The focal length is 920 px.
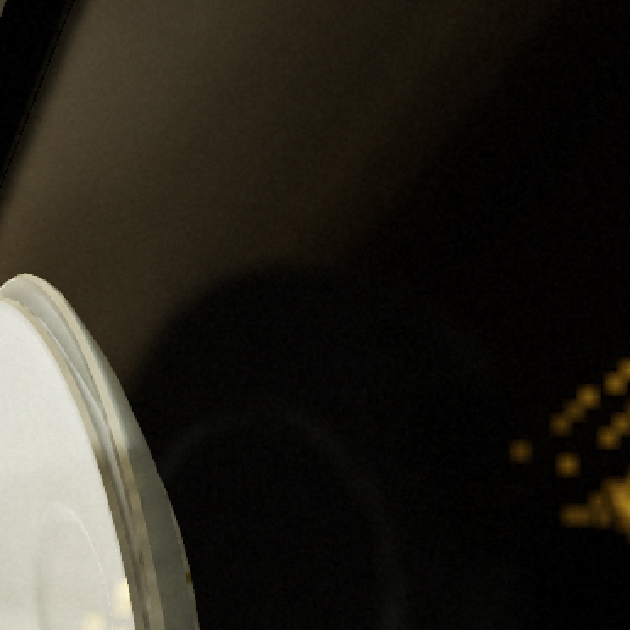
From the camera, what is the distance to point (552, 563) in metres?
0.151

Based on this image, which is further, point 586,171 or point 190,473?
point 190,473

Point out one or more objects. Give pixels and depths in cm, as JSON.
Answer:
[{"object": "white saucer", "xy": [176, 622], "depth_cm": 14.7}]

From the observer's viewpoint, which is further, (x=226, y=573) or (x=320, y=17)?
(x=226, y=573)

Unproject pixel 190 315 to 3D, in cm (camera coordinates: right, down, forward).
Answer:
(-3.0, 0.0, 22.0)

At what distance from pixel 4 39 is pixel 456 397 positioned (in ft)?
0.592

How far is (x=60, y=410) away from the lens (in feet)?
0.642

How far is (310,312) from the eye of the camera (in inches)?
7.42

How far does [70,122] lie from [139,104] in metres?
0.038

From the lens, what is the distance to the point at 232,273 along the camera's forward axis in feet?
0.677

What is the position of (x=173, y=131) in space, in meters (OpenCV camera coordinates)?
(-0.034, -0.044, 0.219)

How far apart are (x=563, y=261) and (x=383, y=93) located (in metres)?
0.047

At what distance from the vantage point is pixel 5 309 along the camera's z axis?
0.617ft

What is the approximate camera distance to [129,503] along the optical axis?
0.484 ft

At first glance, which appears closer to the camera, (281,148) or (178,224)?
(281,148)

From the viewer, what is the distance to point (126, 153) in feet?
0.774

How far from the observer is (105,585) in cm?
18.8

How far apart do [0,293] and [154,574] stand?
100 mm
